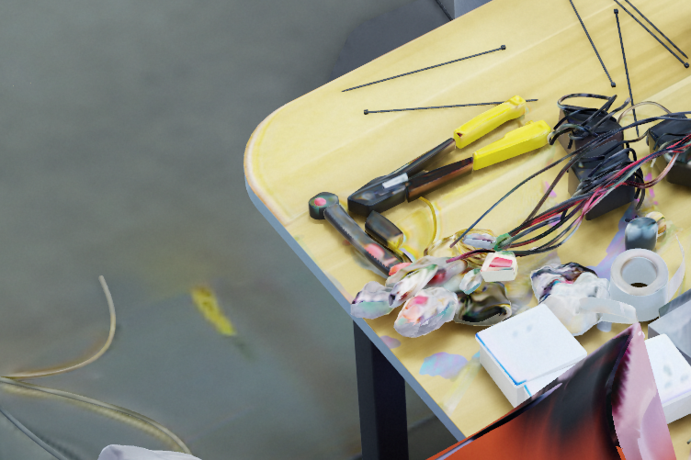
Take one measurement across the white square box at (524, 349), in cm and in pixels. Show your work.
Real span ≈ 9.4 cm
Edge pixels: (489, 374), (561, 323)
Span in pixels = √((561 − 489)² + (374 − 323)²) = 88 px
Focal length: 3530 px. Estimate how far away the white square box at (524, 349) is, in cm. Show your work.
Distance = focal length × real span / span in pixels = 3530 × 9.4 / 88 = 377.1 cm
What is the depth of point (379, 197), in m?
3.904
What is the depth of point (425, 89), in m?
4.045
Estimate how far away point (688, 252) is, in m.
3.859
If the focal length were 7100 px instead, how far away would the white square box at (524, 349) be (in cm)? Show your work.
Distance = focal length × real span / span in pixels = 7100 × 9.4 / 88 = 758.4 cm
